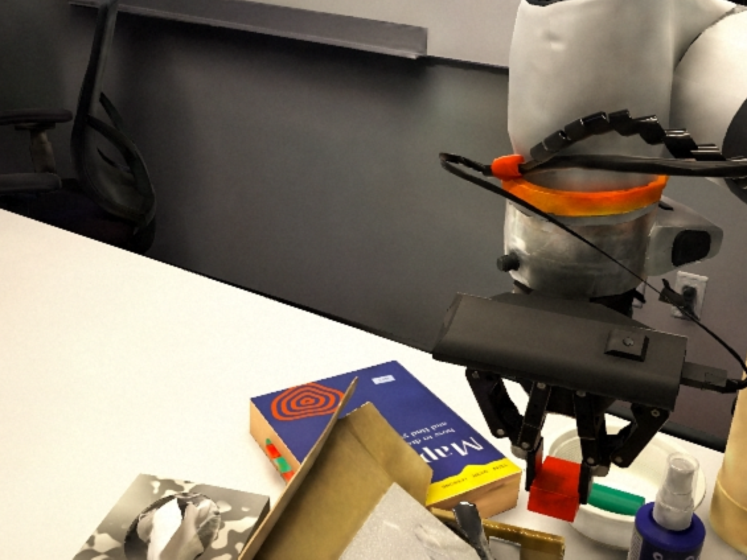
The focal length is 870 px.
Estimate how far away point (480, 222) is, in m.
2.284
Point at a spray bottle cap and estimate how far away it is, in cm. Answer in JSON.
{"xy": [672, 489], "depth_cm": 61.9}
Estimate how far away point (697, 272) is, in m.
2.030
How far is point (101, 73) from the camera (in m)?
2.183
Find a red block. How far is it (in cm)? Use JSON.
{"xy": [551, 490], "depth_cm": 59.9}
